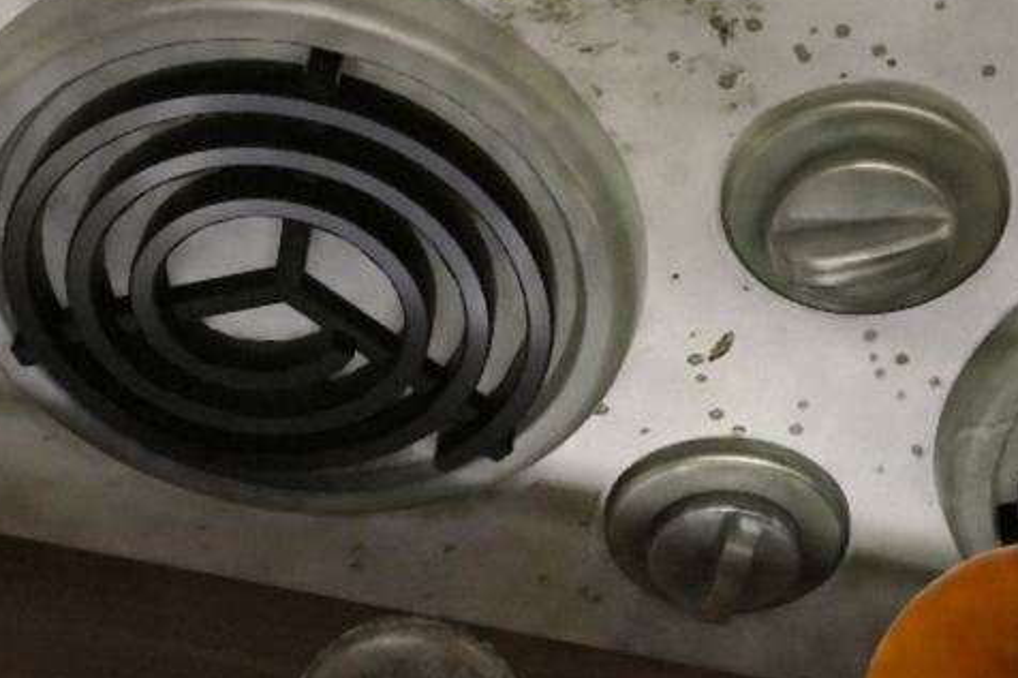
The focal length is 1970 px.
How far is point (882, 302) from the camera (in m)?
0.371
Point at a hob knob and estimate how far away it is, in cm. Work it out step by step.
Location: (895, 244)
Endpoints: (765, 224), (955, 224)
Span in pixels = 955 − 765 = 190 px
Physical span ≈ 3.4 cm
Distance from the camera = focal length × physical span / span in pixels = 1970 × 3.4 / 190 = 35.3 cm
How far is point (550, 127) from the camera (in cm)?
34.7
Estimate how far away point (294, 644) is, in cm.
44.3
